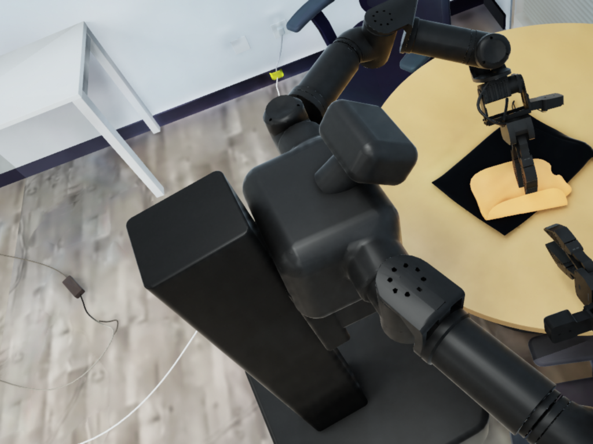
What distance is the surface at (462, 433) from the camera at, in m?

1.47 m

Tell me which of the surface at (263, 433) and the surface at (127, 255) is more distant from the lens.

the surface at (127, 255)

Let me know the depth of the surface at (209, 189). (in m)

0.84 m

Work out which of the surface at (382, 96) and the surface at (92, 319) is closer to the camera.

the surface at (382, 96)

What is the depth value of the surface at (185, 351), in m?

2.21 m

